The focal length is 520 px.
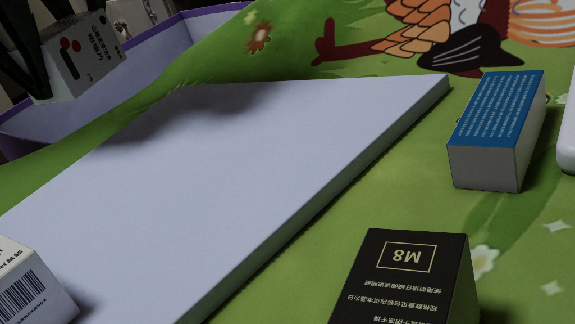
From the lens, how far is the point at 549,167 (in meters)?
0.236

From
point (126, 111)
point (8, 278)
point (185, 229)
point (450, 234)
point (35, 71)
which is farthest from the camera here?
point (126, 111)

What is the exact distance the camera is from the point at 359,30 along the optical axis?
415 mm

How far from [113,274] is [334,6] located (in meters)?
0.288

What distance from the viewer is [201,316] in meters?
0.219

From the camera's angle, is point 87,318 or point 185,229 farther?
point 185,229

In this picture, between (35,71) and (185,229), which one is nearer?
(185,229)

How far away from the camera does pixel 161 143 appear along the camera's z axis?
360 mm

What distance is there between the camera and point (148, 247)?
25.9 centimetres

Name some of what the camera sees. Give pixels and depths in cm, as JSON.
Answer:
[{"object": "white board", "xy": [143, 250], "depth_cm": 25.8}, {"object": "white box", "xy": [75, 41], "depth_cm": 35.6}]

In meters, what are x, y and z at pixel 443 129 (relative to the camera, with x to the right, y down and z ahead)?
(0.087, -0.018, 0.290)

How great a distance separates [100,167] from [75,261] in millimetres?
102

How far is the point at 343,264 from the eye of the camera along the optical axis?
0.738 ft

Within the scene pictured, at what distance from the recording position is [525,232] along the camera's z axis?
0.208 meters

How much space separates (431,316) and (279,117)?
0.701ft

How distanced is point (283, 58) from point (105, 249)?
0.241m

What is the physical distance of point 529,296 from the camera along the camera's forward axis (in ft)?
0.602

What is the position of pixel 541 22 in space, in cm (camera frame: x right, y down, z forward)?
(15.5, -8.5, 31.6)
